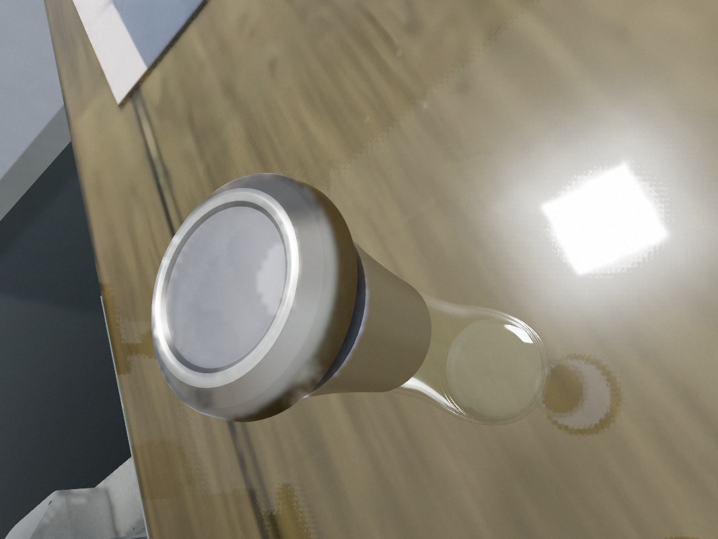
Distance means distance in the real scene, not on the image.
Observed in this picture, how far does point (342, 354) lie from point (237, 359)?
0.025 metres

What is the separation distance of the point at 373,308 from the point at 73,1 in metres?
0.768

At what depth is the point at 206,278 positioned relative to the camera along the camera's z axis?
0.458 feet

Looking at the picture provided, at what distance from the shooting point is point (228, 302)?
0.133m

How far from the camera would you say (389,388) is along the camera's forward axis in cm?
18.4

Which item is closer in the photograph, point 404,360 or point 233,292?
point 233,292

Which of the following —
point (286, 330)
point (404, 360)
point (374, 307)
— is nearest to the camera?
point (286, 330)

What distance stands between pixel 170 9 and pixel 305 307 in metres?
0.565

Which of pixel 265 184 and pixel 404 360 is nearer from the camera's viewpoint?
pixel 265 184

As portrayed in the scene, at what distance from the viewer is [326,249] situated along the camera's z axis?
0.124 meters

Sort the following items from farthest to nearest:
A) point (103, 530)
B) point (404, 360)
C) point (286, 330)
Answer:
point (103, 530)
point (404, 360)
point (286, 330)

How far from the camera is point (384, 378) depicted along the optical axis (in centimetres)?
17.1

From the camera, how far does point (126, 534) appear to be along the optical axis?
46.74 inches

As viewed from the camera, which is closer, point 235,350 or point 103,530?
point 235,350

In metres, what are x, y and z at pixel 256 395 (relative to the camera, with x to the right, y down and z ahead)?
(-0.023, 0.028, 0.124)

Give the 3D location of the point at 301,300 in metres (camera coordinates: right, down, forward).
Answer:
(-0.013, 0.007, 0.121)

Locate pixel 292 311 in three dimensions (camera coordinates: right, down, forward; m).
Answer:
(-0.014, 0.009, 0.120)

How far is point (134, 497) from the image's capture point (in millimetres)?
1203

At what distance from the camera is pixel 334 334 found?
0.404 feet

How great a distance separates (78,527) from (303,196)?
1.286 m

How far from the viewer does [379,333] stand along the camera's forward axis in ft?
0.496

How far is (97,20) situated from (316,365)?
697 mm

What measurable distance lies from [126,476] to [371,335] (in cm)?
128.1
